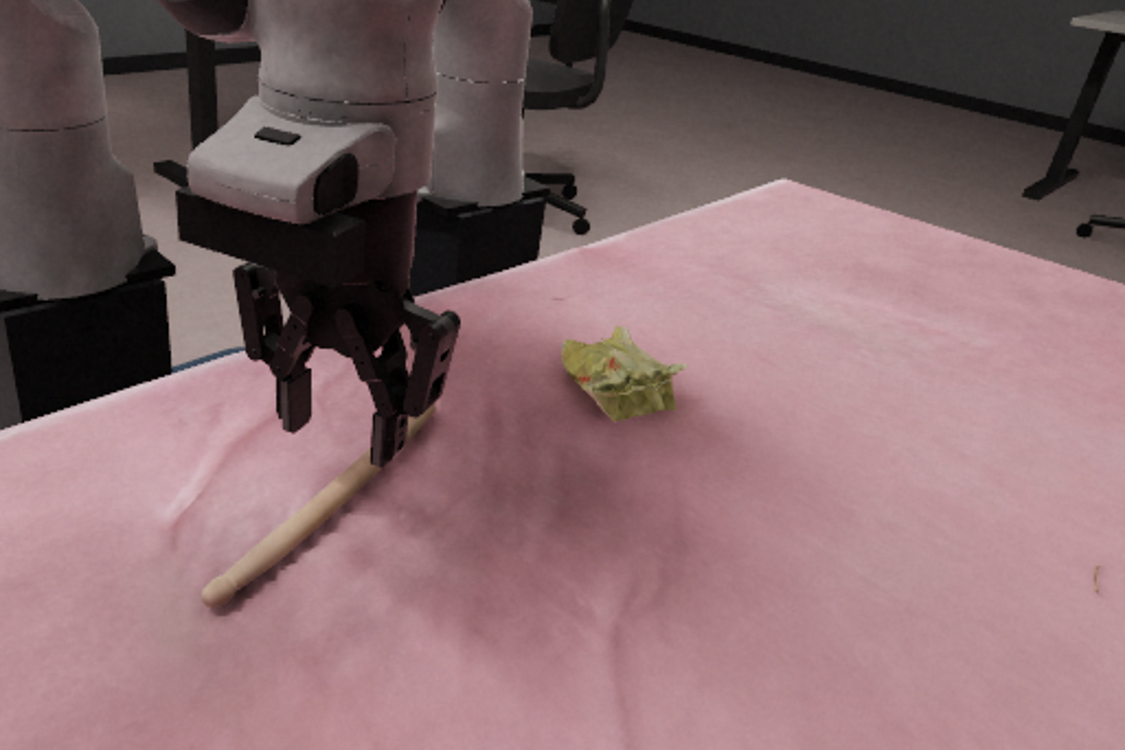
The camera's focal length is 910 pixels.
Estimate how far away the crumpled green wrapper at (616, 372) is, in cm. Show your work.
Physical size ≈ 10.8 cm
Endpoints: (565, 340), (675, 409)
Apparent size = sqrt((675 - 565)^2 + (409 - 340)^2) = 130 px
Depth = focal length * physical size / apparent size = 910 * 10.8 / 130 = 75.6 cm
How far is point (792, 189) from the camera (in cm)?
125.7
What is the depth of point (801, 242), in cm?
107.4
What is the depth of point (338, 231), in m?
0.401
